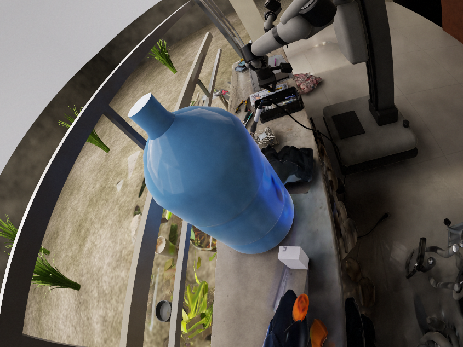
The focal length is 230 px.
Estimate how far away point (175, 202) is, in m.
0.39
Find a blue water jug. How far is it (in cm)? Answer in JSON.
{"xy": [213, 180], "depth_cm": 37.0}
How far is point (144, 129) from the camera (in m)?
0.36
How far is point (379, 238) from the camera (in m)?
0.94
